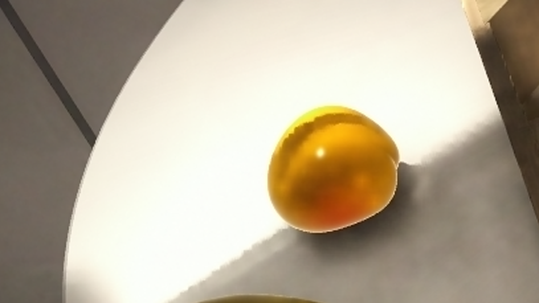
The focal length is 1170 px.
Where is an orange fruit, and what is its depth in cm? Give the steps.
Location: (329, 189)
Edge pixels: (267, 169), (395, 169)
Size in the image = 395 - 267 = 128 px
True size ≈ 5.7 cm
Depth = focal length · true size / size in the image = 1170 · 5.7 / 128 = 52.1 cm
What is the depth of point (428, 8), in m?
0.667
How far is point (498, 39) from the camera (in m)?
0.524
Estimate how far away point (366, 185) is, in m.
0.504
